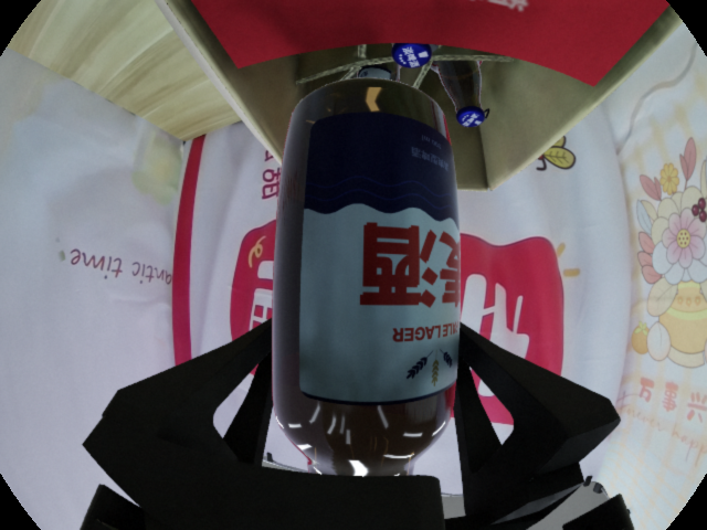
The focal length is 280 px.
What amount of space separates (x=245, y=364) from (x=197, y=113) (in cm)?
65.6

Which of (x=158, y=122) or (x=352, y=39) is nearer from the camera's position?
(x=352, y=39)

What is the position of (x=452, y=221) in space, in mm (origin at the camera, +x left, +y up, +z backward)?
(-32, 14, -86)

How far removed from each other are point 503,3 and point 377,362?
147mm

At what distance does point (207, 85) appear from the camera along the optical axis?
1.389 feet

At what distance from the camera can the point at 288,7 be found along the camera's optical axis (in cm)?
8.2

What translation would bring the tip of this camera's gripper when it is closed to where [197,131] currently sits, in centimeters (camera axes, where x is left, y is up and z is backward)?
(40.3, 36.6, -47.1)

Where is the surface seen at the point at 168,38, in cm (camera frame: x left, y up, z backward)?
(29.7, 36.4, -27.8)

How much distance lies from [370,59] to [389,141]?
200 mm

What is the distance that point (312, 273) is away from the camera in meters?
0.077

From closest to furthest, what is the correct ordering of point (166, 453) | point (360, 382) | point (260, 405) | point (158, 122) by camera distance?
point (166, 453) → point (360, 382) → point (260, 405) → point (158, 122)

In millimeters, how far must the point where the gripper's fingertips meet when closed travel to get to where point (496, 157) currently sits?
248

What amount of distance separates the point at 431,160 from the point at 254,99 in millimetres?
141

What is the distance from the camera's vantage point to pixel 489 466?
62 mm

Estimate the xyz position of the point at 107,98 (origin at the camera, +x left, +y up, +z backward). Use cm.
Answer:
(53.3, 36.0, -36.9)

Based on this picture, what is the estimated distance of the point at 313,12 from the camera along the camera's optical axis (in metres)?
0.087

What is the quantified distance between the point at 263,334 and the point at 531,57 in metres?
0.181

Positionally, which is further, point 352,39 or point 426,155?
point 352,39

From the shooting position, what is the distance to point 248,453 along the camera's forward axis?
0.079 m

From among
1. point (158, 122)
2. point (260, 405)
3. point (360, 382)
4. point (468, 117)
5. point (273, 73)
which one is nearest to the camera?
point (360, 382)

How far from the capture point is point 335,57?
222 millimetres

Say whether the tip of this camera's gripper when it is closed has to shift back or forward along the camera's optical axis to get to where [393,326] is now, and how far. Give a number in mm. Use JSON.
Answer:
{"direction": "back", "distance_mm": 44}

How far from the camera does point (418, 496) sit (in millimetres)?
31

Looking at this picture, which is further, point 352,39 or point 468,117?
point 468,117

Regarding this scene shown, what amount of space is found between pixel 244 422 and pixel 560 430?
0.320 ft

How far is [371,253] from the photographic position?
74mm

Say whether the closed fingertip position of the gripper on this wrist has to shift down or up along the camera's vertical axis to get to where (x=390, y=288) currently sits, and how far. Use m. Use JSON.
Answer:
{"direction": "up", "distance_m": 0.022}
